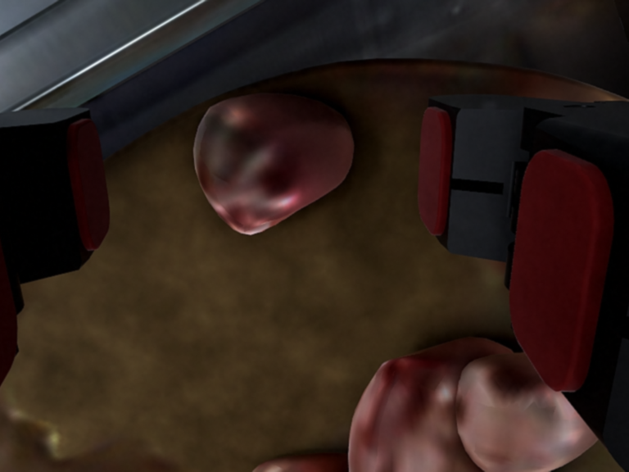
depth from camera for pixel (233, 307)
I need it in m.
approx. 0.261 meters
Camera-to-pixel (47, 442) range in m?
approx. 0.272 meters
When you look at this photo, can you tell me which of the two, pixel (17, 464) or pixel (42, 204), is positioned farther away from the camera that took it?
pixel (17, 464)
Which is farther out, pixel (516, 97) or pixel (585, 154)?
pixel (516, 97)
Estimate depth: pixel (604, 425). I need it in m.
approx. 0.069 meters
